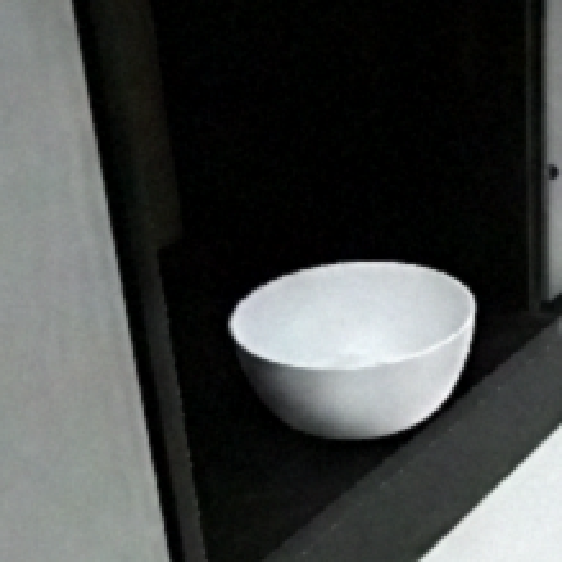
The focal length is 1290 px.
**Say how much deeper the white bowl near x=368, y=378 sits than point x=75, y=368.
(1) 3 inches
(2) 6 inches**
2

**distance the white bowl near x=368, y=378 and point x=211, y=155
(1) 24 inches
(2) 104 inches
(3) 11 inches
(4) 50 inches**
3

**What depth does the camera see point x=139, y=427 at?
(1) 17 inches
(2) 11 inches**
1

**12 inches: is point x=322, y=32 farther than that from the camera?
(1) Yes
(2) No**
1

